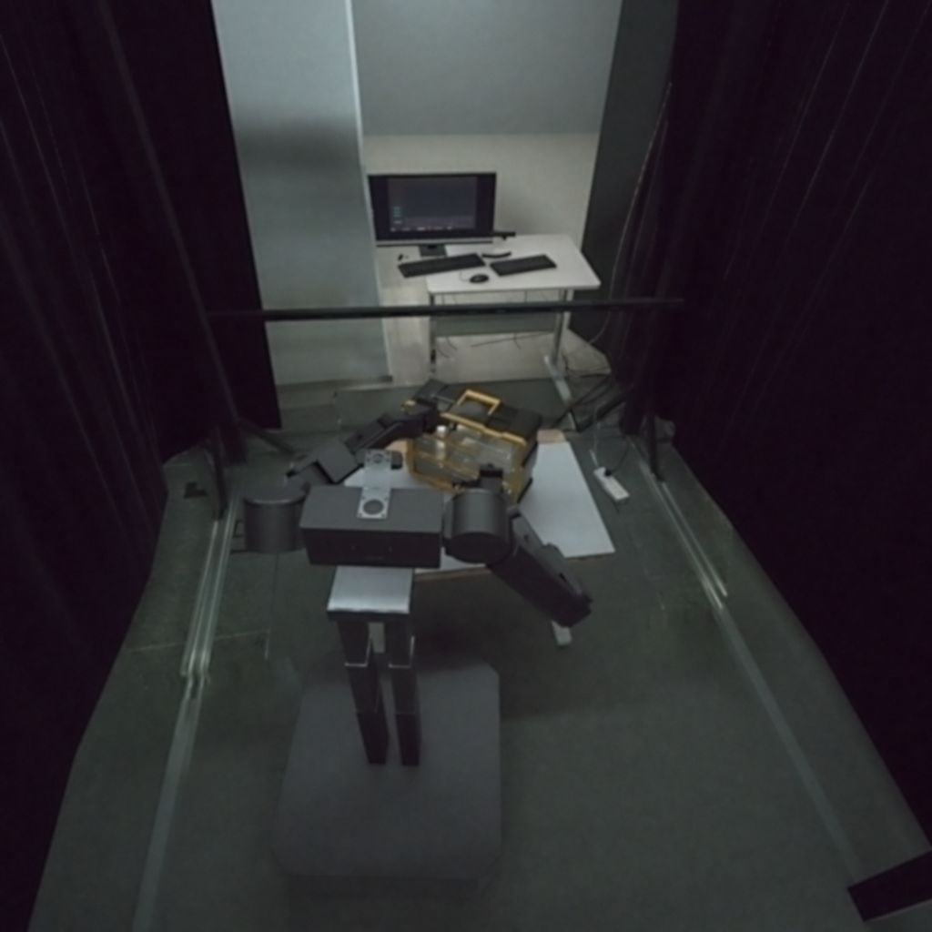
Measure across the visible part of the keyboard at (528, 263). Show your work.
True size ≈ 31.9 cm
Edge pixels: (492, 270), (553, 260)
Size in the image = √((553 − 492)² + (270 − 260)²) = 62 px
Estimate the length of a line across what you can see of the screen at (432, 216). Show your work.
True size ≈ 38.1 cm
Edge pixels: (431, 173), (433, 256)
Size in the image = √((433 − 431)² + (256 − 173)²) = 83 px
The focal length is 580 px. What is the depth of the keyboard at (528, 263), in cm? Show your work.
Depth = focal length × true size ÷ size in the image = 580 × 31.9 ÷ 62 = 298.4 cm
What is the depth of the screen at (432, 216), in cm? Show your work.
Depth = focal length × true size ÷ size in the image = 580 × 38.1 ÷ 83 = 266.2 cm
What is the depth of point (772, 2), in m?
1.804
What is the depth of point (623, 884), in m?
1.655
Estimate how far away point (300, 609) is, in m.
2.270
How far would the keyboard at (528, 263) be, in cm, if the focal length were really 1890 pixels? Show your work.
Depth = focal length × true size ÷ size in the image = 1890 × 31.9 ÷ 62 = 972.4 cm
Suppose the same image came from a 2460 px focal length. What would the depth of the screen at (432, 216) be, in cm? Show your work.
Depth = focal length × true size ÷ size in the image = 2460 × 38.1 ÷ 83 = 1129.2 cm
